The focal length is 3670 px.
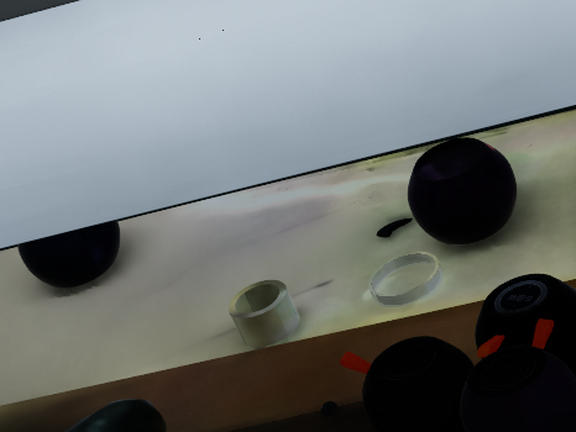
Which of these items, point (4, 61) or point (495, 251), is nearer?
point (4, 61)

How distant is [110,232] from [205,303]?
0.20m

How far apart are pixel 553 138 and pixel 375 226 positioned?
24.8 centimetres

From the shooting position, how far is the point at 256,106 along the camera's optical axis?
3.40m

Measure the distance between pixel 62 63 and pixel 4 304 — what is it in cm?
135.5

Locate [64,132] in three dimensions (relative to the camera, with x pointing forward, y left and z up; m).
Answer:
(3.444, 0.209, 0.078)

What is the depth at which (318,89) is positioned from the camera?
3382 mm

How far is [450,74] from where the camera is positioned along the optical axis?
335.5 cm

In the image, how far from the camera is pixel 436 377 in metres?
4.02

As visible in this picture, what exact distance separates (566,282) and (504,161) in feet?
0.73

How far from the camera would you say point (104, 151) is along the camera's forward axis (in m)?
3.45

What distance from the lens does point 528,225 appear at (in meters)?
4.42

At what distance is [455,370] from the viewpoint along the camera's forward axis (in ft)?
13.24

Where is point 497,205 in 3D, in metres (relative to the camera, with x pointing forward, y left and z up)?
(4.393, -0.251, 0.013)

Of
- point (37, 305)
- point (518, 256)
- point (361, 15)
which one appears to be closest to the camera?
point (361, 15)

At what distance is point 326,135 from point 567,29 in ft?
0.83

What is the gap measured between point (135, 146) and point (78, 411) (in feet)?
3.36

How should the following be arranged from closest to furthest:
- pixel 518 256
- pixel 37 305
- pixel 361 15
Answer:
pixel 361 15 → pixel 518 256 → pixel 37 305

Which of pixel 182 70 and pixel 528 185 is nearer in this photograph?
pixel 182 70

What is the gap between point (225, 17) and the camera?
335.2 cm

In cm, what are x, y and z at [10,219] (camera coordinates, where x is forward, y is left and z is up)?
(350.7, 26.5, -0.3)

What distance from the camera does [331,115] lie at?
3396 millimetres

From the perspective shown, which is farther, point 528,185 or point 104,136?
point 528,185
